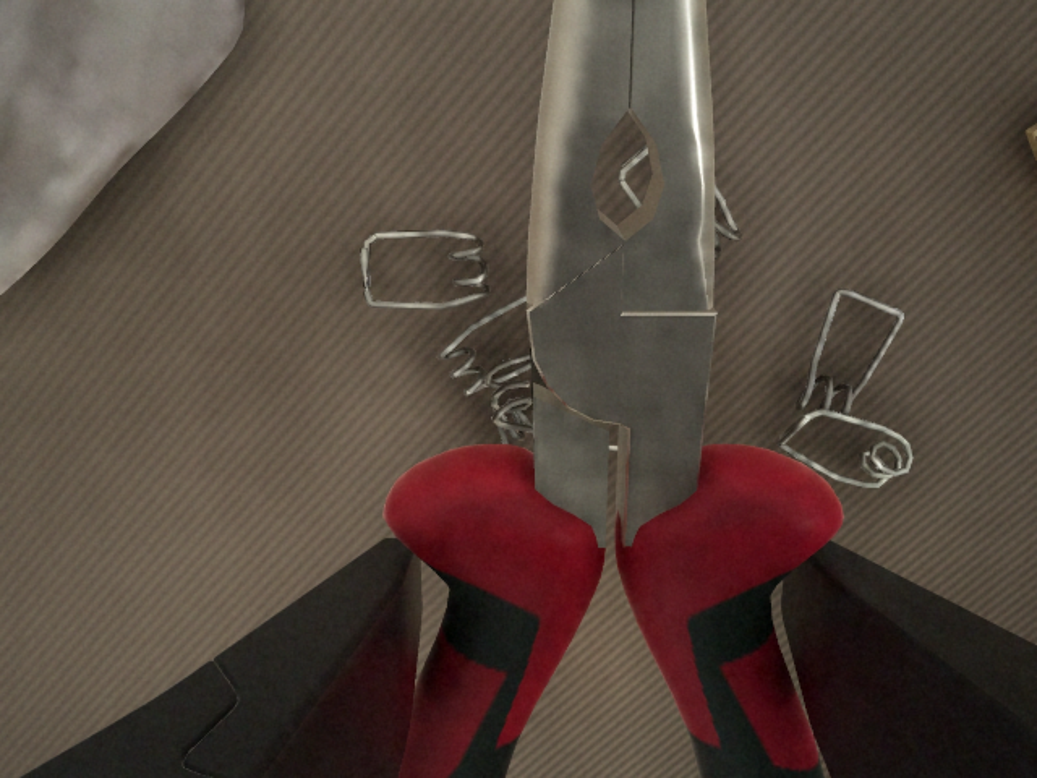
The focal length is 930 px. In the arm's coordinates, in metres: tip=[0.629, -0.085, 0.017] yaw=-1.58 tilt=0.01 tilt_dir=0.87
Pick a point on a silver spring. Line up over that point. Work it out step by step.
Silver spring: pixel (511, 384)
Spot straight below the gripper: (568, 417)
Gap right in the picture ≈ -0.009 m
Gap up in the picture ≈ 0.010 m
Picture right, in the arm's axes = (cos(yaw), sin(yaw)) = (cos(-1.58), sin(-1.58)) = (-0.009, -1.000)
Picture up, in the arm's axes = (-sin(yaw), cos(yaw)) = (1.000, -0.009)
Move = gap right × picture right + gap up × picture up = -0.009 × (-0.009, -1.000) + 0.010 × (1.000, -0.009) = (0.010, 0.009) m
New position = tip + move = (0.629, -0.085) + (0.010, 0.009) = (0.639, -0.076) m
Distance to move = √(0.010² + 0.009²) = 0.013 m
Lined up already (within 0.02 m)? 0.013 < 0.02, so yes
